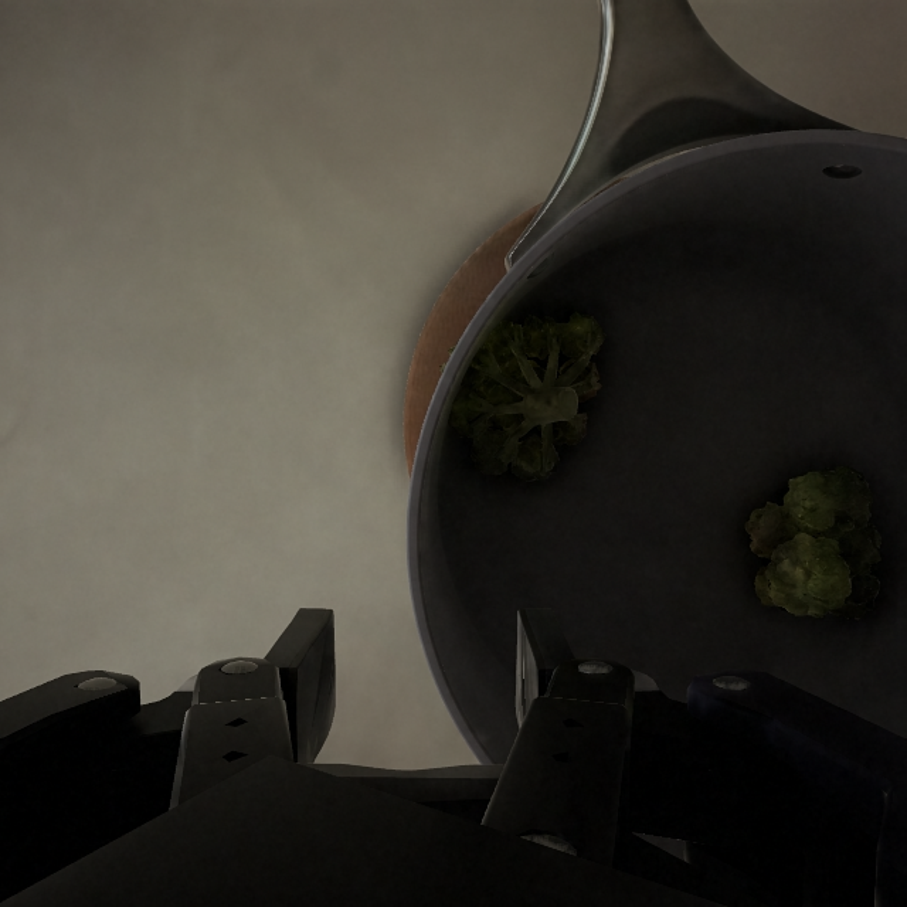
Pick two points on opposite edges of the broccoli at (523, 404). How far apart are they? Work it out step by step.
Real span ≈ 5.8 cm
Edges: (501, 474), (552, 317)
Span in pixels = √((552 − 501)² + (474 − 317)²) = 165 px
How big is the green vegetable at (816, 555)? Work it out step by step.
Real span ≈ 4.9 cm
Edges: (804, 474), (826, 613)
Span in pixels = √((826 − 804)² + (613 − 474)²) = 141 px
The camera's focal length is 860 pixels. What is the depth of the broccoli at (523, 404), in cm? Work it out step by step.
Depth = focal length × real span / span in pixels = 860 × 5.8 / 165 = 30.2 cm
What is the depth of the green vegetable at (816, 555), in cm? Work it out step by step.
Depth = focal length × real span / span in pixels = 860 × 4.9 / 141 = 29.9 cm
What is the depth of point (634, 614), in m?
0.325
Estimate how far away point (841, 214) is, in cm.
26.7
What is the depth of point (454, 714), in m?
0.219
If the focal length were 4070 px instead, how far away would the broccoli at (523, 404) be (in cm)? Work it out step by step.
Depth = focal length × real span / span in pixels = 4070 × 5.8 / 165 = 143.1 cm
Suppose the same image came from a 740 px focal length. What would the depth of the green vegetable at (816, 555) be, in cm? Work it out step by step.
Depth = focal length × real span / span in pixels = 740 × 4.9 / 141 = 25.7 cm
